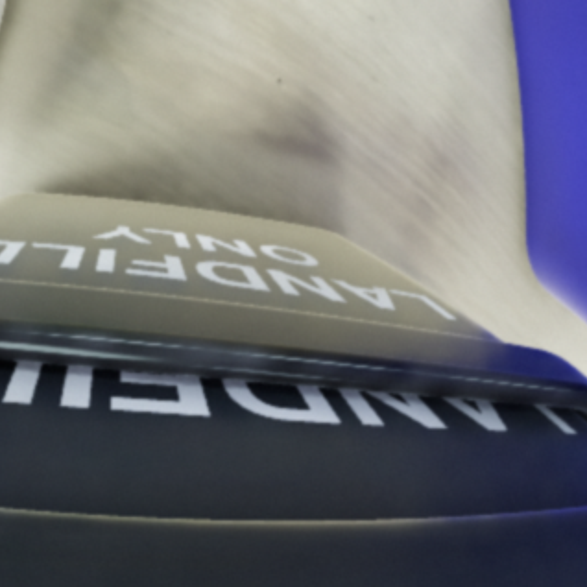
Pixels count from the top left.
When the spot at [196, 464] and the spot at [59, 224] are compared by distance to the camera, the closer is the spot at [196, 464].
Comparing how far the spot at [47, 390] and the spot at [95, 261] are from the camera, the farther is the spot at [95, 261].
A string stretched from the spot at [512, 421] to the spot at [47, 390] would measure 70mm.
In the comparison between the spot at [512, 421] and the spot at [67, 563], the closer to the camera is the spot at [67, 563].
